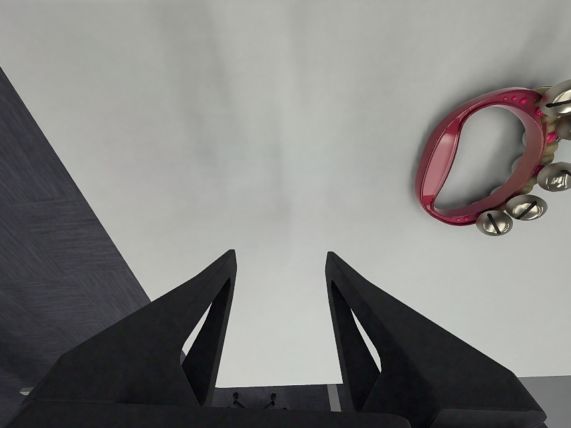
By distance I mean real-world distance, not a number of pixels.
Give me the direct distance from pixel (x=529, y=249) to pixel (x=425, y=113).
About 19.5 cm, straight-line.

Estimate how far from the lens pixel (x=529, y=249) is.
Approximately 23.1 cm.

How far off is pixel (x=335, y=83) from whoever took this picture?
That's 15.1 cm.

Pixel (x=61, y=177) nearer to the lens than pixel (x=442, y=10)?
no

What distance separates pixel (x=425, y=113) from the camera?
The depth is 16.2 cm.

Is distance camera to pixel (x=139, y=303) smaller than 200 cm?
yes

